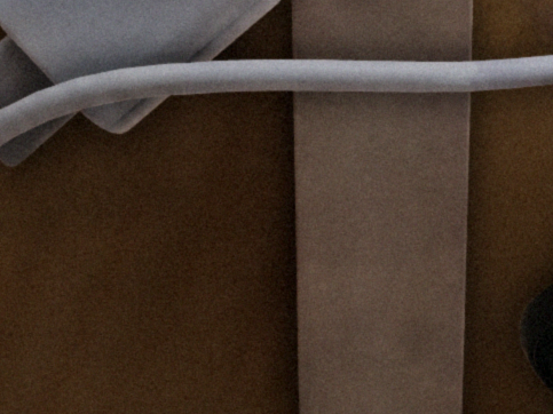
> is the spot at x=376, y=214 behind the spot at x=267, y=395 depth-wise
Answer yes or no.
No
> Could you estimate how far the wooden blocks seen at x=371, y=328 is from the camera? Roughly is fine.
Approximately 0.16 meters
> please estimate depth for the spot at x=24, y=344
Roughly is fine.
Approximately 0.18 meters
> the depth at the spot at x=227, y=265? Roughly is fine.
Approximately 0.18 meters
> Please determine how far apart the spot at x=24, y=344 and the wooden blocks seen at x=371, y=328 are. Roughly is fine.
Approximately 0.06 meters
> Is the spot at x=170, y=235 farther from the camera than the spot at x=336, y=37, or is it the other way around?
The spot at x=170, y=235
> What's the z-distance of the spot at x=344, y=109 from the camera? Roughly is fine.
Approximately 0.15 meters
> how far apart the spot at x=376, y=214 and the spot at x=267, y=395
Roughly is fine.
Approximately 0.04 meters
